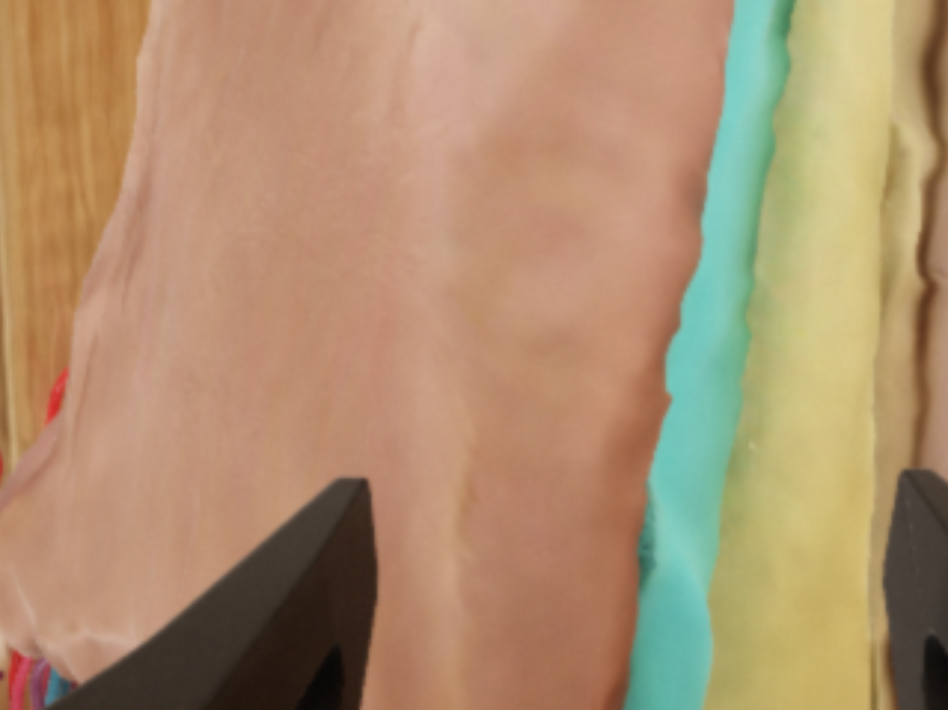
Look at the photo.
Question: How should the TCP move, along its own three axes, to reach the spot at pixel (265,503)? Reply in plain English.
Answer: In the gripper's own frame, the offset from the fingertips to the spot at pixel (265,503) is 69 millimeters left, 76 millimeters down and 88 millimeters forward.

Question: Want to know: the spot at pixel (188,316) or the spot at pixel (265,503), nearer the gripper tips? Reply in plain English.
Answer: Nearer: the spot at pixel (265,503)

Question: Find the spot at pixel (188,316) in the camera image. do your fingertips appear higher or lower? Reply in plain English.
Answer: In the camera image, the fingertips appear lower than the spot at pixel (188,316).

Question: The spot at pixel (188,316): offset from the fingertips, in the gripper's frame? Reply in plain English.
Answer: It's 99 millimeters left, 69 millimeters down and 141 millimeters forward in the gripper's frame.

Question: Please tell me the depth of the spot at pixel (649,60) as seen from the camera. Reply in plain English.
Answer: 201 millimeters, roughly.

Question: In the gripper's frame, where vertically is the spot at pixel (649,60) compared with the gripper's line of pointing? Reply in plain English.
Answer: 7 millimeters up in the tool frame.

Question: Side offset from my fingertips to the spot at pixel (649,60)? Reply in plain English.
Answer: 3 millimeters right, more or less.

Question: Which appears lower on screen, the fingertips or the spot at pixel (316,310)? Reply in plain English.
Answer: In the picture, the fingertips appear lower than the spot at pixel (316,310).

